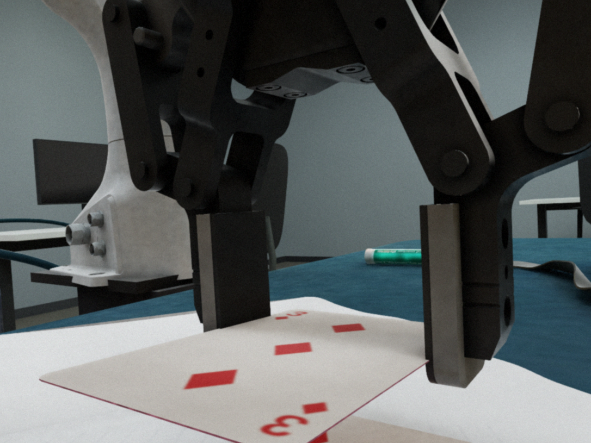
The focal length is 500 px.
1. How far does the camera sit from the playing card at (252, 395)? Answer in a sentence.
It's roughly 0.081 metres from the lens.
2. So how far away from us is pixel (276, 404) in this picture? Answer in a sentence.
Its depth is about 0.077 metres.
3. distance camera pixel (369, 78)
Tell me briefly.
Somewhere near 0.122 metres.
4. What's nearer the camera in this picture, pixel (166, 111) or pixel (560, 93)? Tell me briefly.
Pixel (560, 93), I think.
